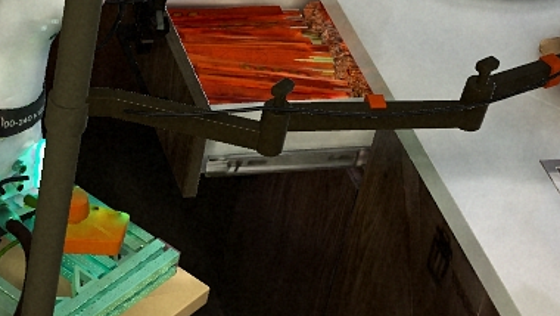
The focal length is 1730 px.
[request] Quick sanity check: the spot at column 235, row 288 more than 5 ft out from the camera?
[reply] Yes.
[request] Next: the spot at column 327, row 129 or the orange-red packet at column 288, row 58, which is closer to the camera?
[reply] The spot at column 327, row 129.
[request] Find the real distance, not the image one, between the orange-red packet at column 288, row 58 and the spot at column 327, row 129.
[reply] Approximately 3.0 ft.
